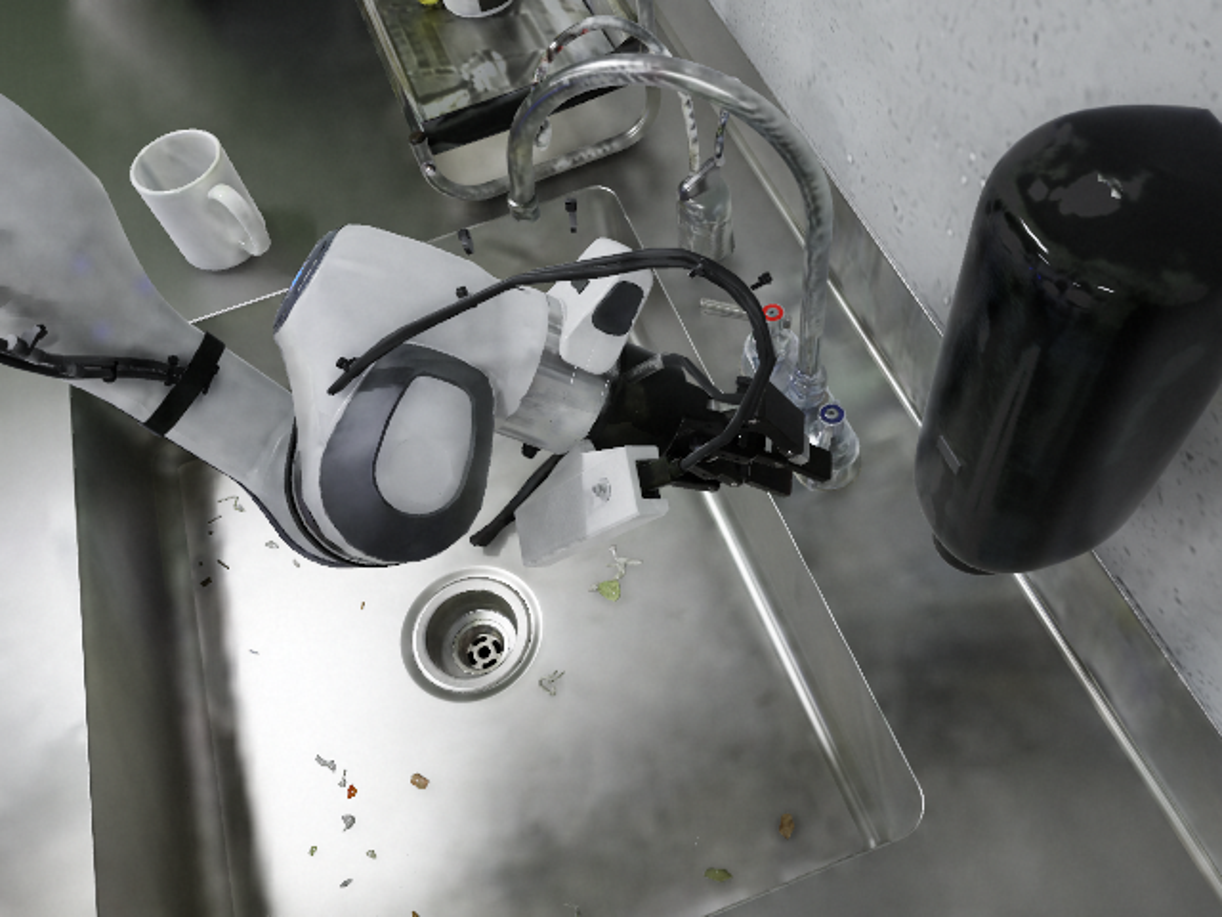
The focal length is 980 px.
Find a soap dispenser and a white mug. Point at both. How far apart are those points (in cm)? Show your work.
Soap dispenser: at (1116, 358), depth ≈ 35.8 cm
White mug: at (220, 203), depth ≈ 88.9 cm
Gap in the image plane ≈ 57.4 cm
Depth gap = 88.9 − 35.8 = 53.1 cm
Total distance = √(gap in the image plane² + depth gap²) = √(57.4² + 53.1²) = 78.2 cm
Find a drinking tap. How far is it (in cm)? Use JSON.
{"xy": [697, 218], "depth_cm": 82.7}
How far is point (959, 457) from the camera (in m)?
0.467
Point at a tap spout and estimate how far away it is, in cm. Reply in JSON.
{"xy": [606, 65], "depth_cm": 55.1}
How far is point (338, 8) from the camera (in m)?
1.149
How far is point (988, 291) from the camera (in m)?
0.384
